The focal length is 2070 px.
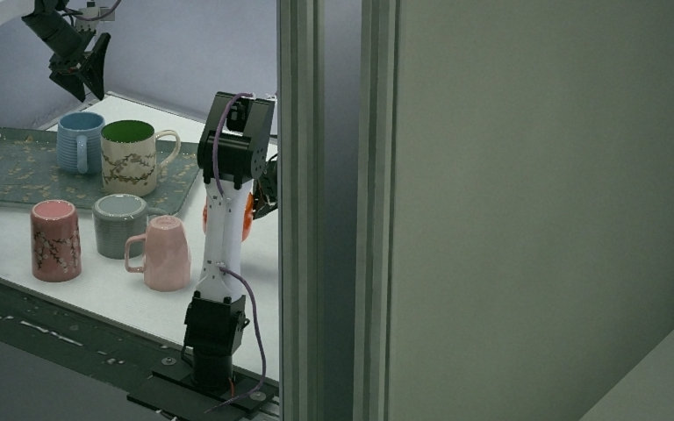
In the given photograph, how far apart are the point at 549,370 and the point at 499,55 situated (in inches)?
25.36

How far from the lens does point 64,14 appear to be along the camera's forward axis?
377.2cm

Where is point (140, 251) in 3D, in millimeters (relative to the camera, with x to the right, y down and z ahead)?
(-347, 72, 3660)

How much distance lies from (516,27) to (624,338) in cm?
83.2

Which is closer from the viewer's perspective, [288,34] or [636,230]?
[288,34]

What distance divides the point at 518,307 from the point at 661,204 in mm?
485

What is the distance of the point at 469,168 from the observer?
9.166 feet

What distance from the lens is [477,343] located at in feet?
9.73

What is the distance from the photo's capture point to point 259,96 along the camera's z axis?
408.5 cm

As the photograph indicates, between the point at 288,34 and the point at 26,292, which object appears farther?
the point at 26,292

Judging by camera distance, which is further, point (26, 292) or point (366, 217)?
point (26, 292)

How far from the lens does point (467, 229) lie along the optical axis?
2837mm

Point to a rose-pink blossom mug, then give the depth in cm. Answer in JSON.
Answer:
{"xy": [55, 261], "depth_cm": 355.4}

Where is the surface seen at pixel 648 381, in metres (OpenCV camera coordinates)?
(0.500, 0.274, 3.317)

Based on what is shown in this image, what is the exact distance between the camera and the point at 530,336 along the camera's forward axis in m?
3.12

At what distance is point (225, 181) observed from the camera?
316.2 centimetres

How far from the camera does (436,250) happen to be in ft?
9.11

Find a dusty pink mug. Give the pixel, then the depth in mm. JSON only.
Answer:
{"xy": [175, 261], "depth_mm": 3525}

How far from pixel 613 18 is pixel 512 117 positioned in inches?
11.71

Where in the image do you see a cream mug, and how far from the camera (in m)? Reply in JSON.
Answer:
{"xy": [125, 161], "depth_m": 3.808}
